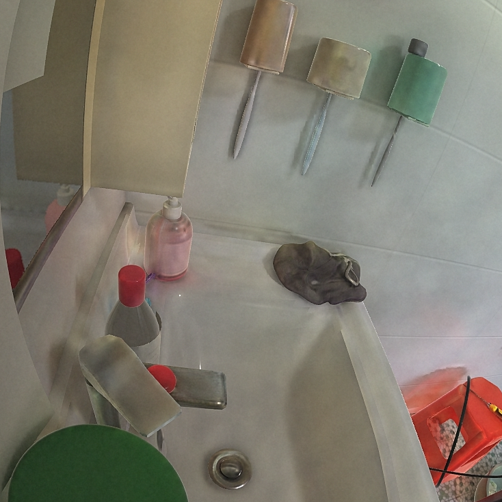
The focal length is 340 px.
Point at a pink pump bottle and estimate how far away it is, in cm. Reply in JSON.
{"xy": [170, 262], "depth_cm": 53.4}
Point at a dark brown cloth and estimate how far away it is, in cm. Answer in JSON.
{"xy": [319, 285], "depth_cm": 61.4}
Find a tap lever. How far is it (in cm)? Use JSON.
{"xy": [126, 379], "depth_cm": 23.8}
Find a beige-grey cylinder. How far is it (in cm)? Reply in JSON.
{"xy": [332, 55], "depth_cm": 41.0}
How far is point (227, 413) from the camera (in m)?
0.53
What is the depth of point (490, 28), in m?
0.42
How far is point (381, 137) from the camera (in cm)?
57.0
